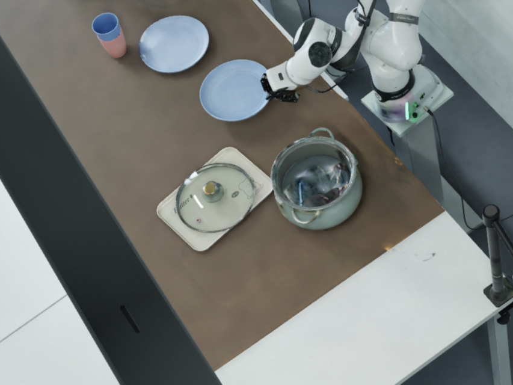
[request] width check, the blue cup near (103, 26) vs 0.12 feet: is it wider
Answer in JSON.
[reply] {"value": true}
[request] Does the blue plate near (186, 34) fit in 1 foot of space side to side? Answer in JSON.
[reply] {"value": true}
[request] 0.4 feet wide hole, the clear glass pot lid near (224, 200) pass or not
Answer in JSON.
[reply] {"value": false}
